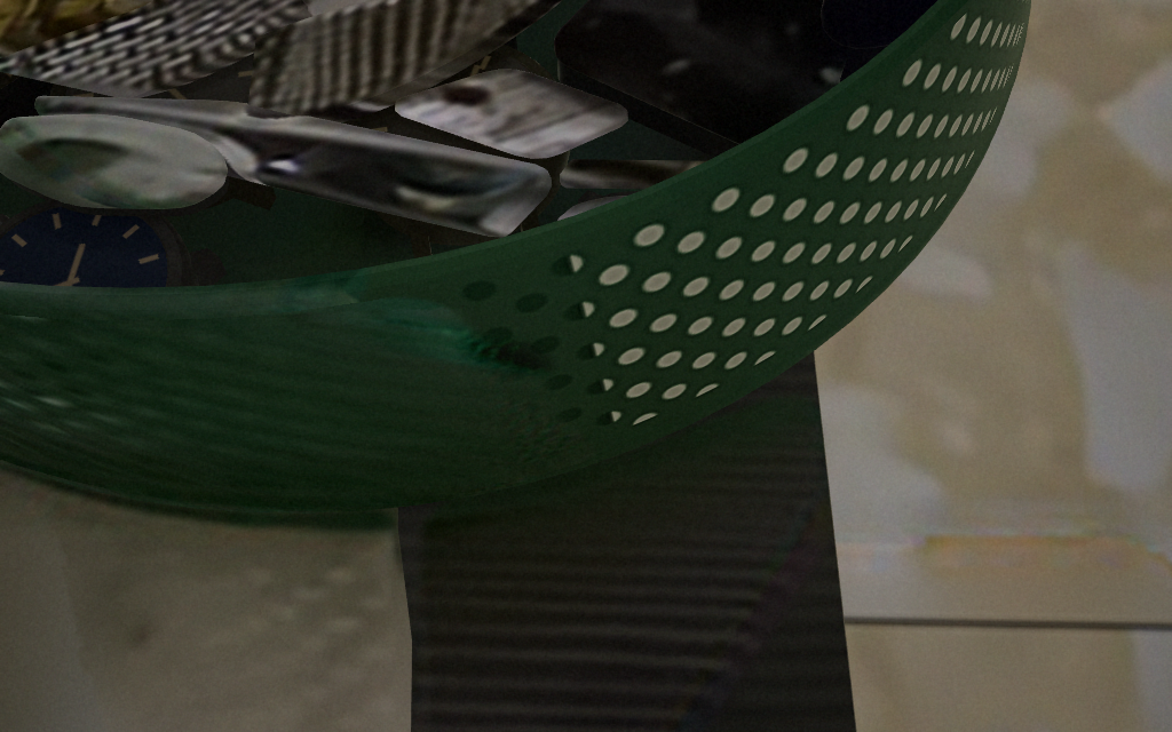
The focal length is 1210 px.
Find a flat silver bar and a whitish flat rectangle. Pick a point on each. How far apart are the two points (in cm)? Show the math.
Flat silver bar: at (433, 170), depth ~ 17.2 cm
Whitish flat rectangle: at (529, 129), depth ~ 17.7 cm
Offset in the image plane ~ 1.5 cm
Depth offset = 17.7 - 17.2 = 0.5 cm
Distance = sqrt(offset in the image plane**2 + depth offset**2) = sqrt(1.5**2 + 0.5**2) = 1.6 cm
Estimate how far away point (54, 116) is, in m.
0.174
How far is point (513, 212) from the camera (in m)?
0.168
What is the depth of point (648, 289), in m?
0.135
